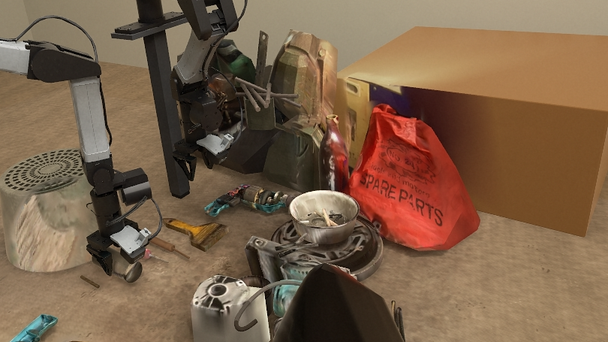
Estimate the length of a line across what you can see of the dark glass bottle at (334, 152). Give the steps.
Actual span ≈ 7.4 cm
Edges: (318, 153), (348, 152)
Apparent span = √((348 - 318)² + (153 - 152)²) = 30 px
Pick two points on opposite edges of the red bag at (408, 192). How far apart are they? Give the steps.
Actual span ≈ 36.3 cm
Edges: (367, 131), (447, 249)
Apparent span = √((447 - 367)² + (249 - 131)²) = 143 px
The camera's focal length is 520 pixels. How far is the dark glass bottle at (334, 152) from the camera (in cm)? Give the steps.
Depth = focal length · actual span / apparent span = 520 · 7.4 / 30 = 128.3 cm
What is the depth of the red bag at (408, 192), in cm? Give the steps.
Depth = focal length · actual span / apparent span = 520 · 36.3 / 143 = 132.0 cm
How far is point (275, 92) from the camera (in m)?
1.373
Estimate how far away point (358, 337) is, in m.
0.662
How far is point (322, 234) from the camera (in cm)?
115.6
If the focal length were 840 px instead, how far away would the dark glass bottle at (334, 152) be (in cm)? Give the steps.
Depth = focal length · actual span / apparent span = 840 · 7.4 / 30 = 207.2 cm
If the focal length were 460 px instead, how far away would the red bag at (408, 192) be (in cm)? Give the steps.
Depth = focal length · actual span / apparent span = 460 · 36.3 / 143 = 116.8 cm
